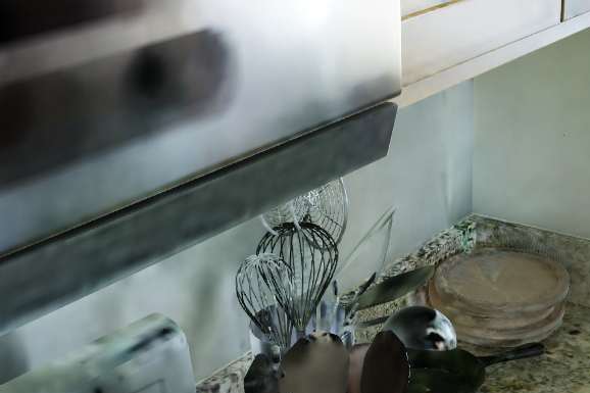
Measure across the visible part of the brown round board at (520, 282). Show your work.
Physical span: about 19.0 cm
Opposite edges: (434, 282), (569, 282)
Apparent span = 569 - 434 = 135 px
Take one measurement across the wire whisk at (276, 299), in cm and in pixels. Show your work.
Physical span: about 6.4 cm
Opposite edges: (238, 299), (297, 299)
Apparent span = 297 - 238 = 59 px
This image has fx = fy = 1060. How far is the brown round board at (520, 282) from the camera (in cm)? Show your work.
Depth = focal length * physical span / apparent span = 1060 * 19.0 / 135 = 149.2 cm
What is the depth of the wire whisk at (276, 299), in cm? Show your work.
Depth = focal length * physical span / apparent span = 1060 * 6.4 / 59 = 115.0 cm
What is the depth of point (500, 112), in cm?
159.8
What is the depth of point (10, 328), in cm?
52.6
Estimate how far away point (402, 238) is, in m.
1.546
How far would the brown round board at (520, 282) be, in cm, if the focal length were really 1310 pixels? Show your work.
Depth = focal length * physical span / apparent span = 1310 * 19.0 / 135 = 184.4 cm
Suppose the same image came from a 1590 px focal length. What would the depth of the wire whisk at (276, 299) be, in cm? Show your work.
Depth = focal length * physical span / apparent span = 1590 * 6.4 / 59 = 172.5 cm
